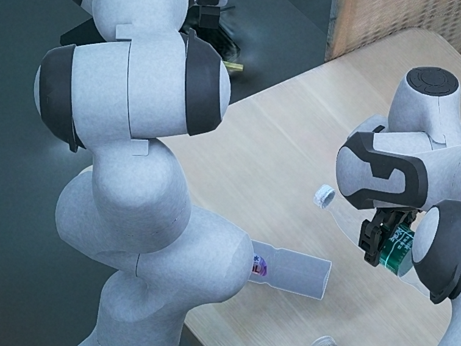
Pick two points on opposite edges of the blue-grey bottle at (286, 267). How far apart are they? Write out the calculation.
True span: about 5.6 cm
Endpoints: (281, 289), (291, 250)
Span in pixels = sqrt((291 - 281)^2 + (289 - 250)^2) = 40 px
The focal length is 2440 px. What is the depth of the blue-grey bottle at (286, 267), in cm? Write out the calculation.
Depth = focal length * true span / span in pixels = 2440 * 5.6 / 40 = 341.6 cm
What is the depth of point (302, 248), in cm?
354.4
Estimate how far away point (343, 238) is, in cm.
357.1
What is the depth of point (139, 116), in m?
2.727
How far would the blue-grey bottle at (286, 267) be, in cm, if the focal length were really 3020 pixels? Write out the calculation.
Depth = focal length * true span / span in pixels = 3020 * 5.6 / 40 = 422.8 cm
